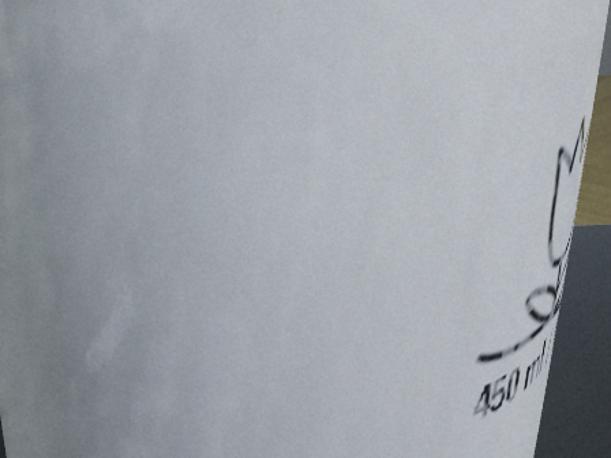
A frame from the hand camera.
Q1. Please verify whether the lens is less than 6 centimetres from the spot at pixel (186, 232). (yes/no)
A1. No.

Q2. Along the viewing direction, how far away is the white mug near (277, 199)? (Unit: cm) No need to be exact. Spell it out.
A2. Eleven centimetres.

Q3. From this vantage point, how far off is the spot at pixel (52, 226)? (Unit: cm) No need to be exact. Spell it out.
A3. Twelve centimetres.

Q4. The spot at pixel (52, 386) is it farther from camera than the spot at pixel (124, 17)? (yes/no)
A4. Yes.

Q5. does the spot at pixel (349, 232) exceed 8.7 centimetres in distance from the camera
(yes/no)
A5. Yes.

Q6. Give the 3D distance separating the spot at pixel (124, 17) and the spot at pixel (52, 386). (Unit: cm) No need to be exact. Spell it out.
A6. Five centimetres.

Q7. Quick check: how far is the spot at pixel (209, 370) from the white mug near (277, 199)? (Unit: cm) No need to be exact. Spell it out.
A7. Two centimetres.

